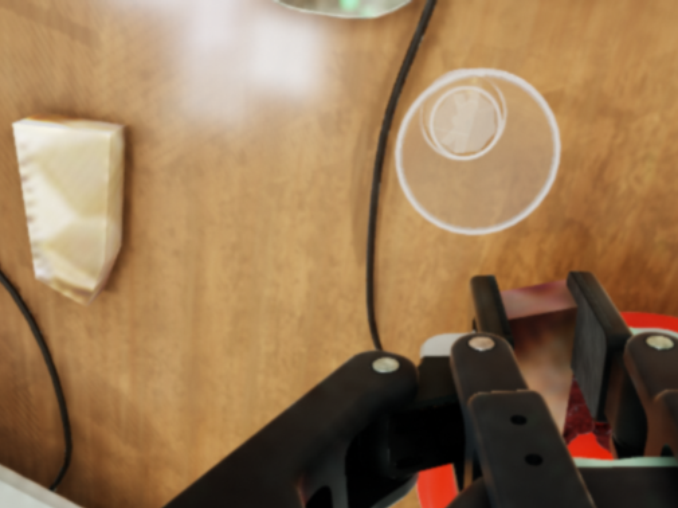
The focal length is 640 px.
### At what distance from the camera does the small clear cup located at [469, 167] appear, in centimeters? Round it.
23 cm

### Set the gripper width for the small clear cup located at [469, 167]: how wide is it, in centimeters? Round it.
5 cm

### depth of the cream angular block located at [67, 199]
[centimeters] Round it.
23 cm

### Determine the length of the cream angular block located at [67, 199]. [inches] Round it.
3 in

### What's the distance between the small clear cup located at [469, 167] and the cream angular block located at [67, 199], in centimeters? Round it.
15 cm

